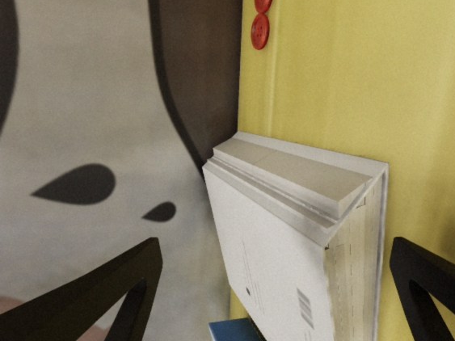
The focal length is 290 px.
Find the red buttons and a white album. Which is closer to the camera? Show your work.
Red buttons: at (260, 32), depth ~ 23.9 cm
White album: at (320, 317), depth ~ 14.3 cm
Compare the depths: 14.3 < 23.9
Closer: white album
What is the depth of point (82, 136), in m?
0.230
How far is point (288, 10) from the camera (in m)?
0.206
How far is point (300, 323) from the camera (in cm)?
16.8
